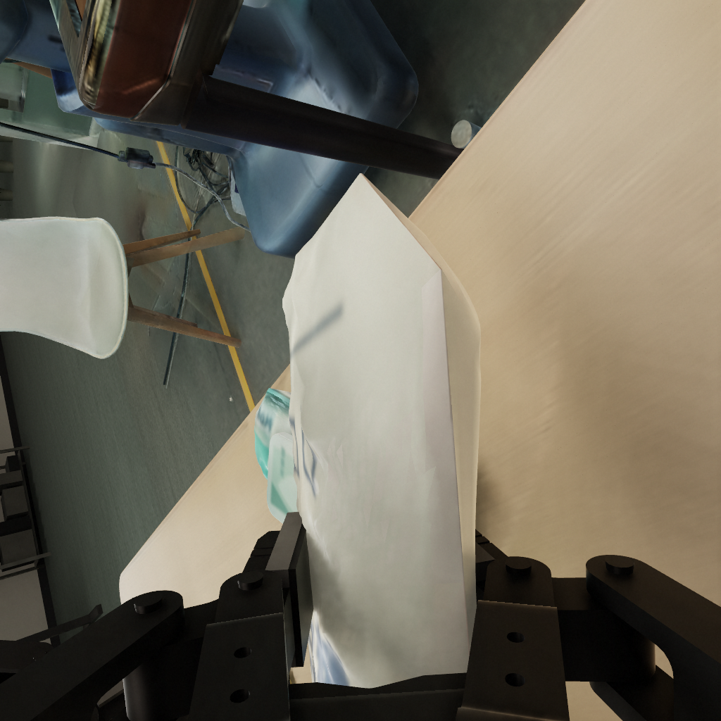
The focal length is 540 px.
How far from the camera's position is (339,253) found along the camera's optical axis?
9.9cm

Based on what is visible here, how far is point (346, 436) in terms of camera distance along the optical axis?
100mm

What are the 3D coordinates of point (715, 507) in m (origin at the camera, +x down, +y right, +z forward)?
(0.060, 0.146, 0.222)

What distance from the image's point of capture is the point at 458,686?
7.7cm

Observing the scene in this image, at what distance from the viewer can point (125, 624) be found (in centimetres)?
9.5

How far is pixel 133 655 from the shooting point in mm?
90

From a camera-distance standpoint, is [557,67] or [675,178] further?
[557,67]

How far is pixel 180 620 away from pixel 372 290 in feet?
0.231

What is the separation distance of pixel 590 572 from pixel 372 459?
48 mm

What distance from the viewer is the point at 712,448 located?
0.221m

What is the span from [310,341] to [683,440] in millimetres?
190

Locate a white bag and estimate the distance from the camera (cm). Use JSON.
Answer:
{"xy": [372, 527], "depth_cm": 10.2}

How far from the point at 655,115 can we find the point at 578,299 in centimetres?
8.2

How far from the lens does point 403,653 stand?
10.3 cm

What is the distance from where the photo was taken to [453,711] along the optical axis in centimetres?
7.1

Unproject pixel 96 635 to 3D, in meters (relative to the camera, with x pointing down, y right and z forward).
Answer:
(0.047, -0.045, 0.093)

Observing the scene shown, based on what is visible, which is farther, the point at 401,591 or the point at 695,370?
the point at 695,370

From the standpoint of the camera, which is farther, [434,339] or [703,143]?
[703,143]
